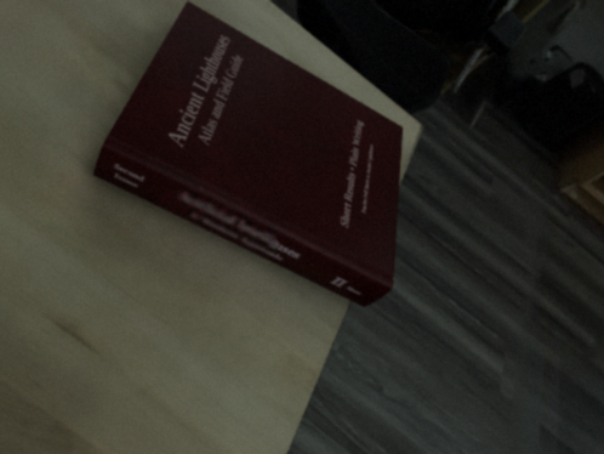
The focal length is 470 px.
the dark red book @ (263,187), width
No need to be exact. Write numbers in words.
Nine inches
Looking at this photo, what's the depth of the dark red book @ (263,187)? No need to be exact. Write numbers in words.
Fourteen inches
